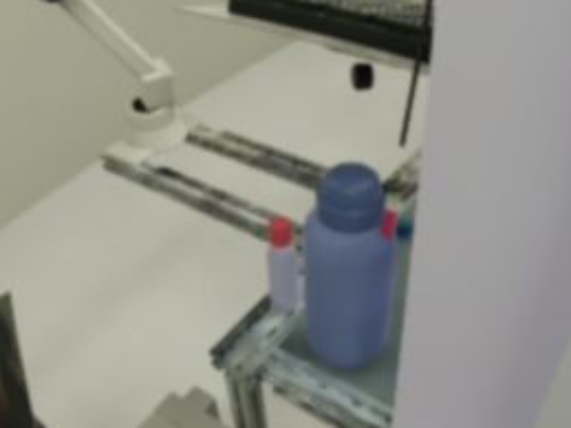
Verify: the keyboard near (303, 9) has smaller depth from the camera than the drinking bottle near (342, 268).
yes
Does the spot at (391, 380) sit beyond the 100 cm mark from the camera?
no
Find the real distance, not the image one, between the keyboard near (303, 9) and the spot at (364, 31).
5.7 cm
